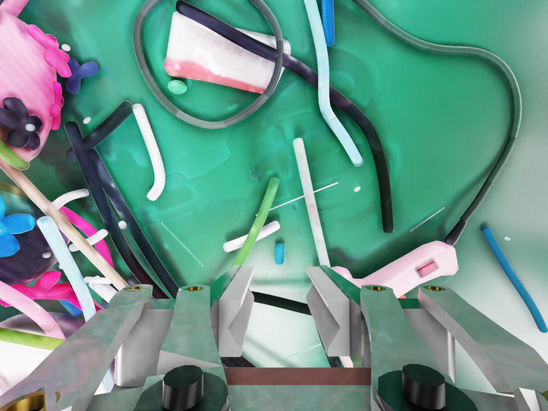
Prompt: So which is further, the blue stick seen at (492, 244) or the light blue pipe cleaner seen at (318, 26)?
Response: the blue stick

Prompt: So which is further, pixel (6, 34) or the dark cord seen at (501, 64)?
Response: the dark cord seen at (501, 64)

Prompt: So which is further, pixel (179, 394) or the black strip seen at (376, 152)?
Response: the black strip seen at (376, 152)

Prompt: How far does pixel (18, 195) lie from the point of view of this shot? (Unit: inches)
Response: about 6.1 in

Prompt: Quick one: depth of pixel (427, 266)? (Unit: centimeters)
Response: about 19.0 cm

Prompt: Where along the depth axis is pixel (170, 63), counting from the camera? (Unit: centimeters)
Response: about 18.2 cm

